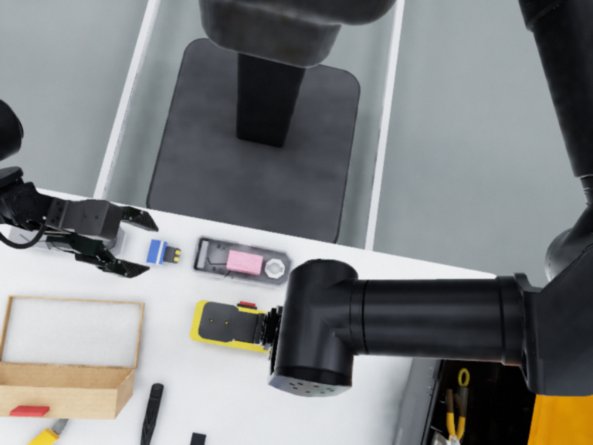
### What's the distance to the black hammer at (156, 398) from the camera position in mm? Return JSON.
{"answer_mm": 795}

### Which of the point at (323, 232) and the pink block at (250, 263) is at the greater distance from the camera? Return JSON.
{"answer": "point at (323, 232)"}

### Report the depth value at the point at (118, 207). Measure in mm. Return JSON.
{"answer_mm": 592}

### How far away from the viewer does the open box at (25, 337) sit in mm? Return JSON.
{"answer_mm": 802}

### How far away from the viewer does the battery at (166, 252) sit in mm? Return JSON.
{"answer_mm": 851}

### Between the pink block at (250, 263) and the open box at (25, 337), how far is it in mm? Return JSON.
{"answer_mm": 419}

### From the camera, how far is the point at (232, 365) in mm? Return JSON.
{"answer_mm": 844}

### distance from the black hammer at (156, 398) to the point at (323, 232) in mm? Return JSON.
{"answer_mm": 698}

